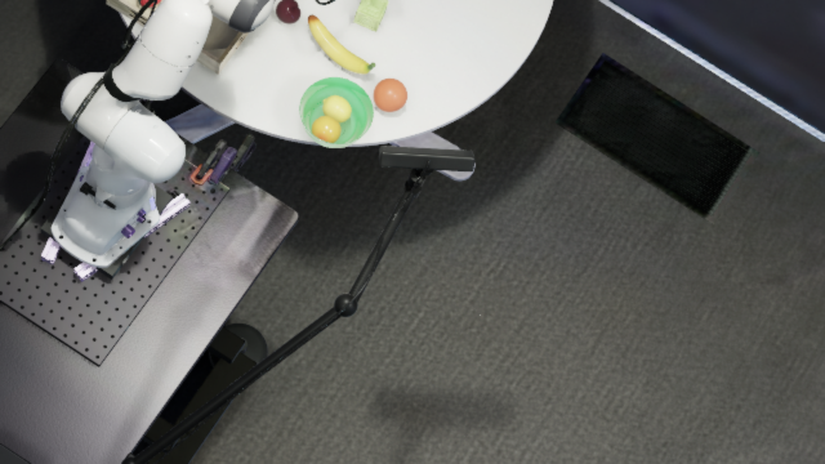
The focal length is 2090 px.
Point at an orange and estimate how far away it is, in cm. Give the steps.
Location: (396, 96)
Edge pixels: (372, 95), (407, 95)
Size in the image = 407 - 372 = 35 px
Real size ≈ 7.1 cm
Depth = focal length × real size / size in the image = 2090 × 7.1 / 35 = 424.0 cm
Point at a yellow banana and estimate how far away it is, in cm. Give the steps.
Location: (333, 49)
Edge pixels: (308, 25), (367, 73)
Size in the image = √((367 - 308)² + (73 - 25)²) = 76 px
Real size ≈ 16.6 cm
Depth = focal length × real size / size in the image = 2090 × 16.6 / 76 = 456.5 cm
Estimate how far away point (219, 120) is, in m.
5.109
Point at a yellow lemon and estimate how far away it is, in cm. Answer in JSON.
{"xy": [340, 106], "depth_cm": 431.9}
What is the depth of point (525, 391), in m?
5.009
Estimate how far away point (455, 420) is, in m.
4.956
